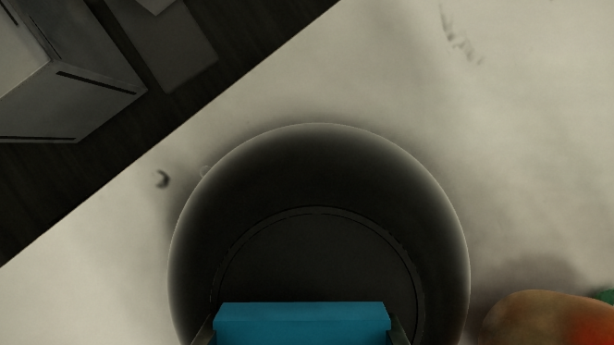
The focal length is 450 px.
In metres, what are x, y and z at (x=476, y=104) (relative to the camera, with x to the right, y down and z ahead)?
(0.096, -0.039, 0.256)

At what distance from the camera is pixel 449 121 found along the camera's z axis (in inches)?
10.14

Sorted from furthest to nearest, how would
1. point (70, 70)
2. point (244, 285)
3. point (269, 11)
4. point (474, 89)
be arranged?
point (269, 11) > point (70, 70) > point (474, 89) > point (244, 285)

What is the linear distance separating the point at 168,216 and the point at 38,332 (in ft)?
0.35

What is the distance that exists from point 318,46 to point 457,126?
9.1cm

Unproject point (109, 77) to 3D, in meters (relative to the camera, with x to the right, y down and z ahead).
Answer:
(-0.383, -0.184, 0.887)

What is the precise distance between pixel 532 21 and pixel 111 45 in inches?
39.21

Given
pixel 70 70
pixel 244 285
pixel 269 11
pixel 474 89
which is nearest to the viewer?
pixel 244 285

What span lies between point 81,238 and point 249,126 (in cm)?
12.0

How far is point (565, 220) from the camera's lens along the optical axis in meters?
0.26

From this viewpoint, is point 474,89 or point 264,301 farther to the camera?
point 474,89

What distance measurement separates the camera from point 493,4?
0.25m

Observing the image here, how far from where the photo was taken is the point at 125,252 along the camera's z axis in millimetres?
269

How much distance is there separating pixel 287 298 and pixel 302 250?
0.02 metres

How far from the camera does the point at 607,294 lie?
0.849ft

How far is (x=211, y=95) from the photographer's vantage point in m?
1.10

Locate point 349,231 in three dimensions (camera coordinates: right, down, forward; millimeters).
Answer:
(18, 26, 196)

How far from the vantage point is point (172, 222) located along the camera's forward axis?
26.6cm

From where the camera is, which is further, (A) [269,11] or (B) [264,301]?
(A) [269,11]

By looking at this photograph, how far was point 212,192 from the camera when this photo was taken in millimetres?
216

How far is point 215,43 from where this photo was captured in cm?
109.6

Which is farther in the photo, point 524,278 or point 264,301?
point 524,278

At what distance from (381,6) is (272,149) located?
10.6cm
